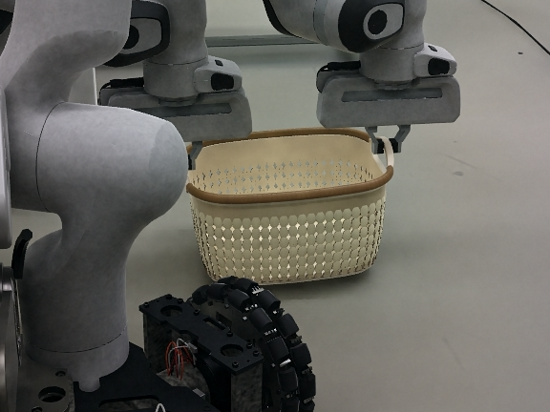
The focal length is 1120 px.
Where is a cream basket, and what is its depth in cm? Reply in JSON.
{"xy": [235, 222], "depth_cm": 150.4}
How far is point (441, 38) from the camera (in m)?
2.612
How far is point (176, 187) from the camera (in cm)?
106.7
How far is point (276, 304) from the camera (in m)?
1.191
